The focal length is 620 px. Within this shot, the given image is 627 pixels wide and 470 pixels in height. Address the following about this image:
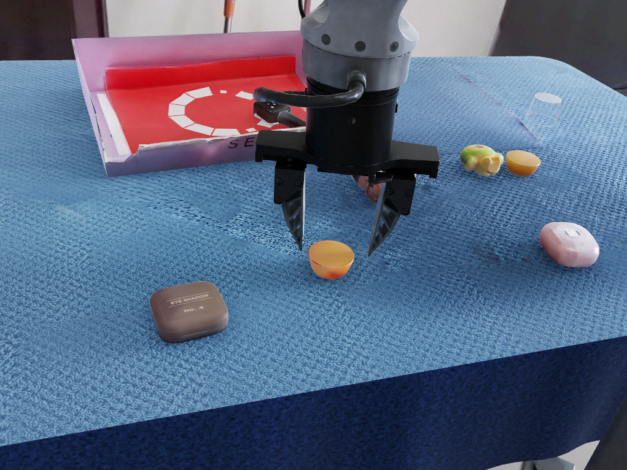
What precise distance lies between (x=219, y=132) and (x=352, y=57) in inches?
14.03

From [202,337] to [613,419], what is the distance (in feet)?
0.939

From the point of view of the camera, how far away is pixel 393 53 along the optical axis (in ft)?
1.330

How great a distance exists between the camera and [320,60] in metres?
0.416

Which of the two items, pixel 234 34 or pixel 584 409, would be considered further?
pixel 234 34

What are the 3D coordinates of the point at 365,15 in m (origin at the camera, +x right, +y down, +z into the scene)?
(0.032, -0.135, 0.384)

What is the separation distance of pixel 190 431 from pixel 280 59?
596 millimetres

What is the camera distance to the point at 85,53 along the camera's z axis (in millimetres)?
774

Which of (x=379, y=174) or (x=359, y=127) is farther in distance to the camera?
(x=379, y=174)

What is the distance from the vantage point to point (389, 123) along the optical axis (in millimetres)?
452

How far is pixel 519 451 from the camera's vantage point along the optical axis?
56.9 cm

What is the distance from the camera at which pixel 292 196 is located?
0.508 meters

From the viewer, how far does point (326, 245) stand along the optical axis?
547 mm

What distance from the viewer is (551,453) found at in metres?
0.582

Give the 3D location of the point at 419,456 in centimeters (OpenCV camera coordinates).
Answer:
(8.7, 18.1, 51.1)

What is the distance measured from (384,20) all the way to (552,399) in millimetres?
347

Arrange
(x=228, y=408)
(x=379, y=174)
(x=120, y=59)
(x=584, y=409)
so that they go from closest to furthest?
(x=228, y=408) < (x=379, y=174) < (x=584, y=409) < (x=120, y=59)
